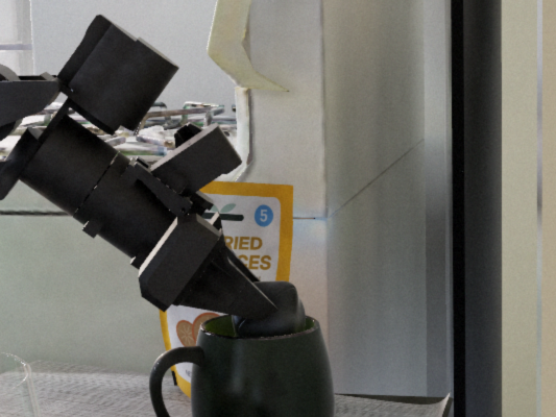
Operator: What distance separates point (x=6, y=100) from the camera? Answer in a sentence.
Robot: I'd estimate 35.8 inches.
Operator: Could you estimate how far point (x=480, y=316) is from the camera? Answer in a sentence.
Robot: It's about 92.6 inches away.
Operator: what depth is point (x=140, y=188) at
Tell me briefly.
Robot: 37.0 inches, roughly.
Operator: Camera-to-point (x=134, y=47) range? Answer in a sentence.
Robot: It's about 36.2 inches away.
Operator: Give me the range from the camera to point (x=222, y=241). Answer in a sentence.
Robot: It's 36.0 inches away.
